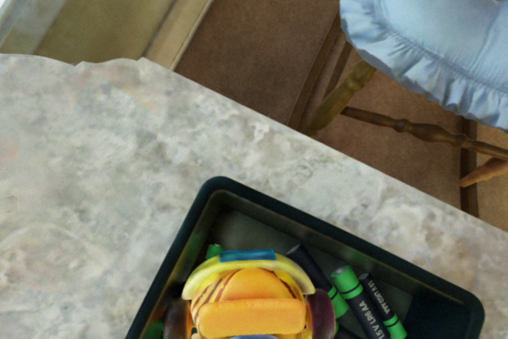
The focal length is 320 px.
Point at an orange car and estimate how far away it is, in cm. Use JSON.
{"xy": [256, 320], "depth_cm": 14.2}
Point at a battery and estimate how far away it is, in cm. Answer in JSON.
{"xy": [390, 324], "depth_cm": 20.3}
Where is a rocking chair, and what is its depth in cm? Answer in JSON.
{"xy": [469, 199], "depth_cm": 74.0}
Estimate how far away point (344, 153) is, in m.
0.824
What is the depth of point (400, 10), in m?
0.363
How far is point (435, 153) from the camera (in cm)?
82.6
